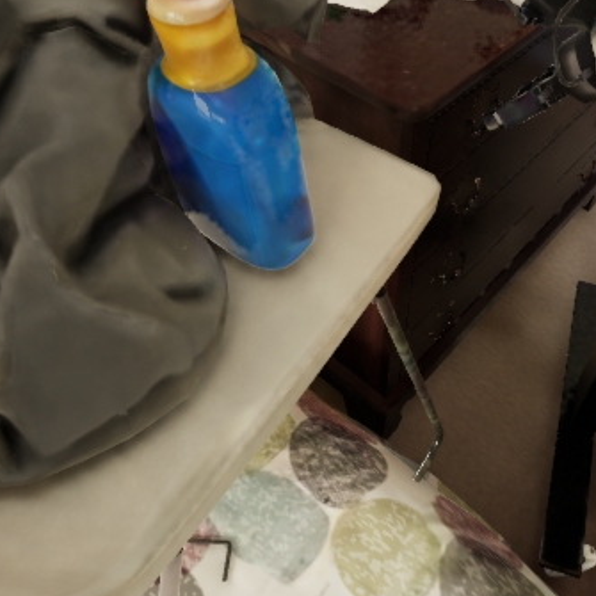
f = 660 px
Query: The surface at (168, 22) — depth? (Unit: meters)
Result: 0.331 m
Query: The surface at (38, 0) — depth? (Unit: meters)
Result: 0.379 m
Query: The dark wooden furniture near (497, 221) — depth? (Unit: meters)
Result: 1.138 m
Query: The surface at (426, 338) — depth? (Unit: meters)
Result: 1.190 m
Query: The blue spray bottle near (205, 141) — depth? (Unit: meters)
Result: 0.378 m
Query: The surface at (449, 333) — depth? (Unit: meters)
Result: 1.284 m
